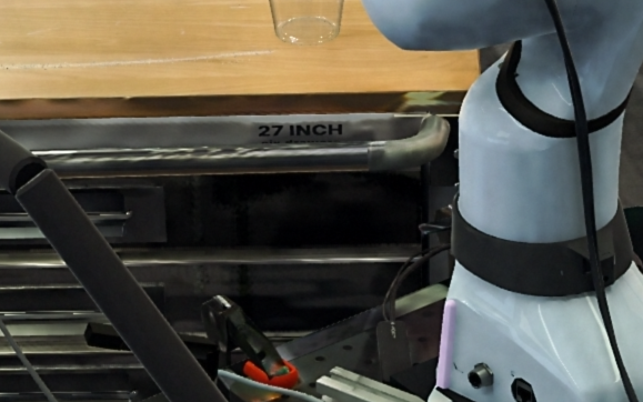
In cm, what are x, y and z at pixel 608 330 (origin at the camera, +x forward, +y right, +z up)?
(233.3, 19.2, -8.7)

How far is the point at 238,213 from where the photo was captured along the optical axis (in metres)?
2.738

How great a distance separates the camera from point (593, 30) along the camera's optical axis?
7.567 ft

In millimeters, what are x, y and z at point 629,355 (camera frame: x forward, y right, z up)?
(2359, 209, -105)

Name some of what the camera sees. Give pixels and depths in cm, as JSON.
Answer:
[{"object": "clear plastic cup", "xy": [299, 8], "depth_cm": 274.6}]

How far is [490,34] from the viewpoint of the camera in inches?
89.40

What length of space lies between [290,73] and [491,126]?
41.5 cm

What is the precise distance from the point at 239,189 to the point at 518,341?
1.378ft

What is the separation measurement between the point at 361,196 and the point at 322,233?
46 mm

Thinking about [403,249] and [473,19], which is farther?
[403,249]

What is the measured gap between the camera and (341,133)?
2.715 meters

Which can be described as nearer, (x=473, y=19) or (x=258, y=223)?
(x=473, y=19)

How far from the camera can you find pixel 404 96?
8.850ft

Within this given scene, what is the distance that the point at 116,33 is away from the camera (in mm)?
2795

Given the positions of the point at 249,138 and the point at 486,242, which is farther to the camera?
the point at 249,138

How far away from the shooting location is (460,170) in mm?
2386

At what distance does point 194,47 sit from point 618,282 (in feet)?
1.719

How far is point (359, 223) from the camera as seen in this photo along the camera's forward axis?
2.741m
